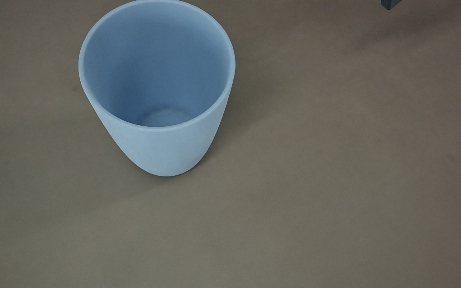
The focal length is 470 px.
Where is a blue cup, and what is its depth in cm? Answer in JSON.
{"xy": [146, 106], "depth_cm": 33.4}
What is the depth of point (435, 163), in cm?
35.1
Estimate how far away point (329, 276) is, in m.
0.314
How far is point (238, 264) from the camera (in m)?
0.311
